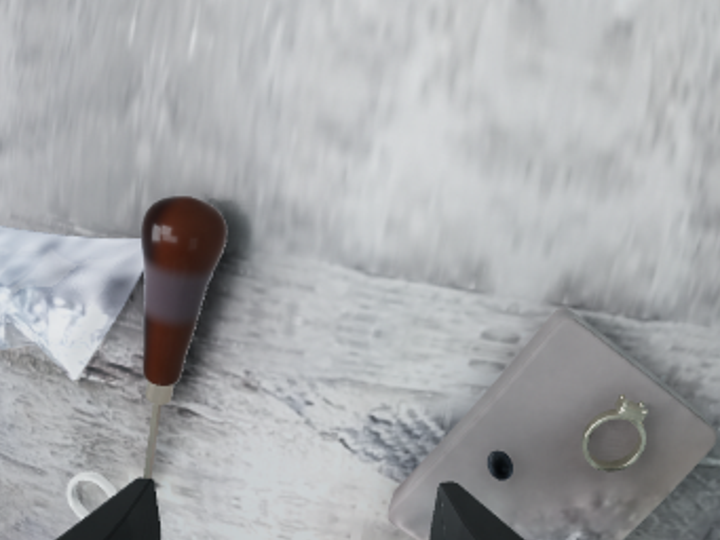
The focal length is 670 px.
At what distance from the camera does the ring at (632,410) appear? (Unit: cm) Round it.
Roughly 16 cm.
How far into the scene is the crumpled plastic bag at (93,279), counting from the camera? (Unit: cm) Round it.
Roughly 20 cm from the viewpoint.
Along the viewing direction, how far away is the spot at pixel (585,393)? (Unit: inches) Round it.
7 in or so.
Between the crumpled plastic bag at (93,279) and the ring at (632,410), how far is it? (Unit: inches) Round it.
That's roughly 6 in.
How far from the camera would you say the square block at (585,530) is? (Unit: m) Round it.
The depth is 0.18 m.
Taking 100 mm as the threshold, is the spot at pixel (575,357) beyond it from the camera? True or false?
True
